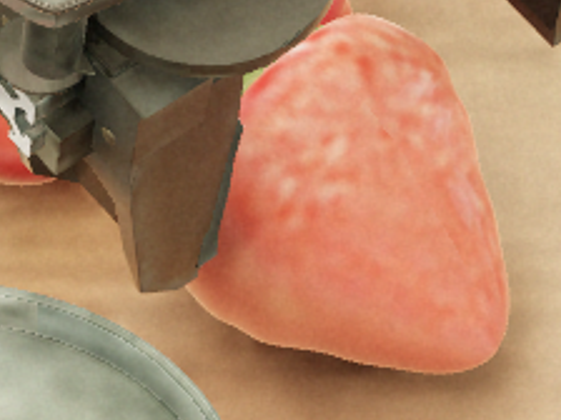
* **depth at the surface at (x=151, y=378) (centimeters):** 40.3
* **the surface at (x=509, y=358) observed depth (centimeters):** 50.7
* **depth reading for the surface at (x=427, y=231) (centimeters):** 48.5
